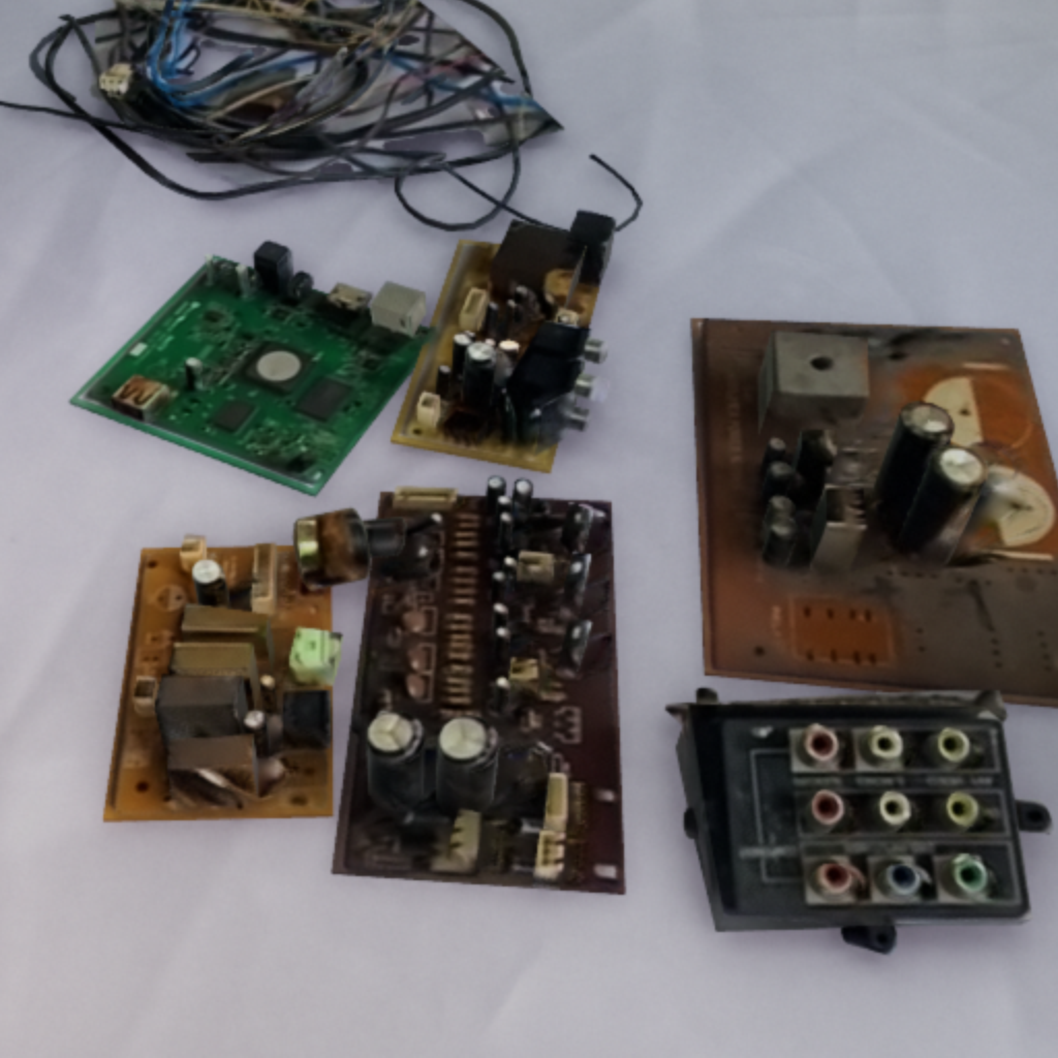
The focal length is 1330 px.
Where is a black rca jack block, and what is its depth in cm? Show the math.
Pixel: (850, 806)
Opposite edges: (684, 821), (1051, 824)
Size in the image = sqrt((1051 - 684)^2 + (824 - 821)^2) = 367 px
True size: about 9.0 cm
Distance = focal length * true size / size in the image = 1330 * 9.0 / 367 = 32.6 cm
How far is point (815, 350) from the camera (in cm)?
44.7
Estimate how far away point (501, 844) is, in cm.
35.4
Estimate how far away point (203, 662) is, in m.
0.367
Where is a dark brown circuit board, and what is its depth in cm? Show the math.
Pixel: (459, 660)
Opposite edges: (353, 692), (617, 682)
Size in the image = sqrt((617 - 353)^2 + (692 - 682)^2) = 264 px
True size: about 7.7 cm
Distance = focal length * true size / size in the image = 1330 * 7.7 / 264 = 38.8 cm
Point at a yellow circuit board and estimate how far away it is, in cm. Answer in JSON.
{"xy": [492, 391], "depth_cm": 45.8}
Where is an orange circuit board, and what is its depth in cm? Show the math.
Pixel: (234, 627)
Opposite edges: (124, 676), (332, 688)
Size in the image = sqrt((332 - 124)^2 + (688 - 676)^2) = 208 px
True size: about 6.2 cm
Distance = focal length * true size / size in the image = 1330 * 6.2 / 208 = 39.6 cm
